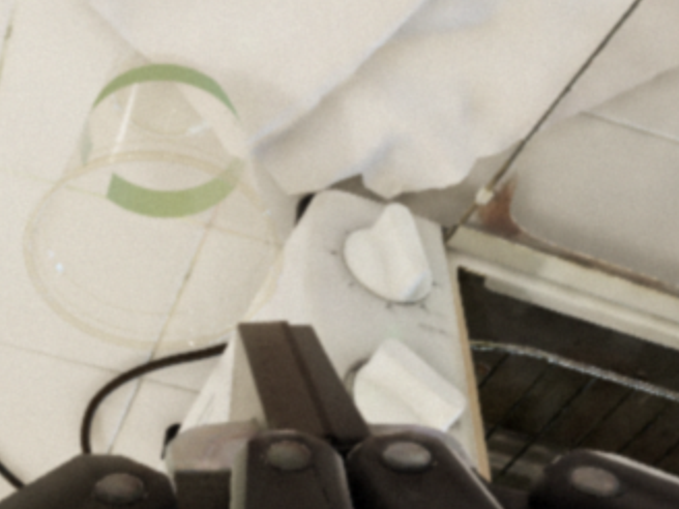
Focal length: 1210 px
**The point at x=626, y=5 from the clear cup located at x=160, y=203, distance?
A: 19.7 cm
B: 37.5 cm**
A

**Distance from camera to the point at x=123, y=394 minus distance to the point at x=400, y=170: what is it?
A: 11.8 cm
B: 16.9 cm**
A

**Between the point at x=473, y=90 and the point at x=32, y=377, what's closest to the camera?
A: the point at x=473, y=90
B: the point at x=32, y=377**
A

